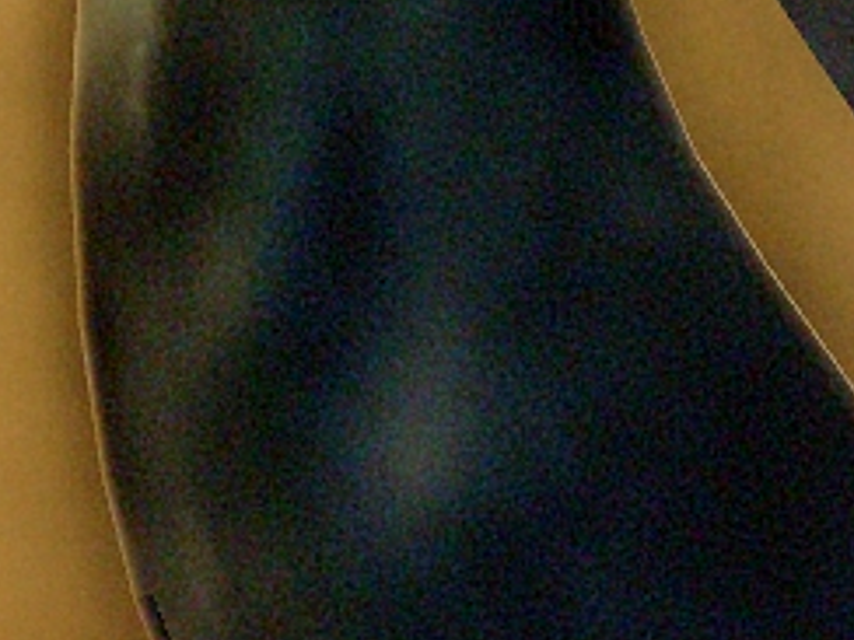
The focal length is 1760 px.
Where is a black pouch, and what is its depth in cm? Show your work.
Pixel: (432, 365)
Edge pixels: (112, 512), (744, 230)
Apparent size = √((744 − 112)² + (512 − 230)²) = 692 px
True size ≈ 4.5 cm
Depth = focal length × true size / apparent size = 1760 × 4.5 / 692 = 11.4 cm
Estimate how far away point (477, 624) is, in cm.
11.0
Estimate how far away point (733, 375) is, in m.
0.11
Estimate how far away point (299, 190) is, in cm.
11.1
